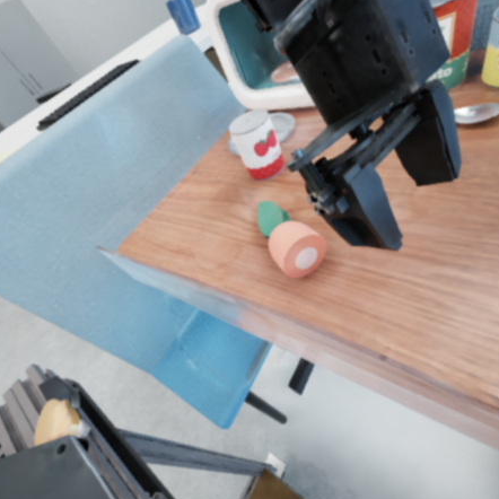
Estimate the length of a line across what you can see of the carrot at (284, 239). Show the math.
Physical size ~ 3.3 cm
Edge pixels: (272, 257), (298, 221)
Size in pixels = sqrt((298 - 272)**2 + (257 - 221)**2) = 44 px
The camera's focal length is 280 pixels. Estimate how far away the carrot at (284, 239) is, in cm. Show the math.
Depth = focal length * physical size / size in pixels = 280 * 3.3 / 44 = 21.0 cm
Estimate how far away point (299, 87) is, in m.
0.381
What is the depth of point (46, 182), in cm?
38.1
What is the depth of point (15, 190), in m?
0.359
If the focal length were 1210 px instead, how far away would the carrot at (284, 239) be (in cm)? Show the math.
Depth = focal length * physical size / size in pixels = 1210 * 3.3 / 44 = 90.8 cm
